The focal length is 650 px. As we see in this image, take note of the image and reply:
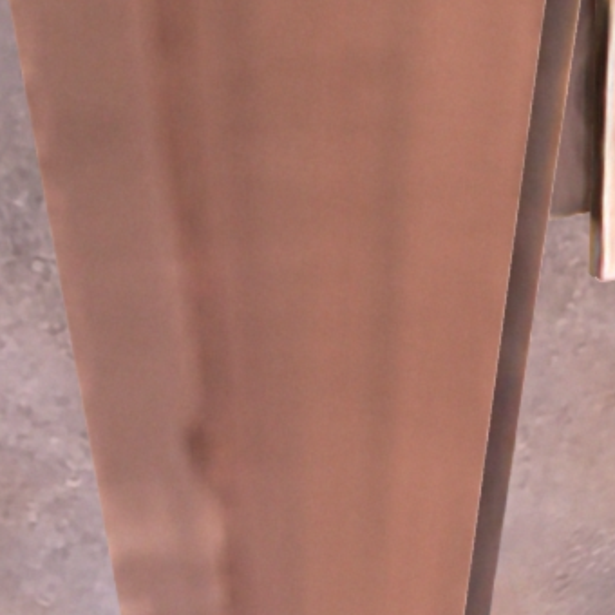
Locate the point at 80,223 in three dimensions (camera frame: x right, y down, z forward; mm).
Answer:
(-34, -12, 94)

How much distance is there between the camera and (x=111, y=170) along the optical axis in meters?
0.091

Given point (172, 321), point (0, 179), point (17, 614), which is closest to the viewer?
point (172, 321)

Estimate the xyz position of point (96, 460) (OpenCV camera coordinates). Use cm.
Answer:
(-3.7, 2.7, 11.6)

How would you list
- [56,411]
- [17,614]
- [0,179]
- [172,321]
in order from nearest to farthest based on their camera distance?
[172,321] < [0,179] < [56,411] < [17,614]

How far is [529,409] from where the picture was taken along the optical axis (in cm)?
115.1

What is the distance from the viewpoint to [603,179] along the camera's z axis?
0.311 metres

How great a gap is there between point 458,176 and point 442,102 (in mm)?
12

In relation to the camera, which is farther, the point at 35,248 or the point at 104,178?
the point at 35,248

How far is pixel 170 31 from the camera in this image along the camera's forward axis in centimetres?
8.3

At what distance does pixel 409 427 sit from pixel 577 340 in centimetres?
106.2

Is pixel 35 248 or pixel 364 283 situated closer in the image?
pixel 364 283

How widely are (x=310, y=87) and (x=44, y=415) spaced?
1026mm

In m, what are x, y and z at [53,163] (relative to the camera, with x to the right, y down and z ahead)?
(-0.036, -0.020, 0.090)

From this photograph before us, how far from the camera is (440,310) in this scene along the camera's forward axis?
0.111m

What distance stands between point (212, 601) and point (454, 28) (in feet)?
0.381

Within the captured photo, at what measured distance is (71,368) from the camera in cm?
97.8

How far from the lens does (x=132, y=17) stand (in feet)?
0.268

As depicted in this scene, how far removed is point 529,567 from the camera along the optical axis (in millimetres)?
1345

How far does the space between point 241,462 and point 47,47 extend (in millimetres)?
76

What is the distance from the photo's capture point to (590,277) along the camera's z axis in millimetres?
1039

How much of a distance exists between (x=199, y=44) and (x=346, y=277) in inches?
1.66

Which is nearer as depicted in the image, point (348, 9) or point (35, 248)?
point (348, 9)
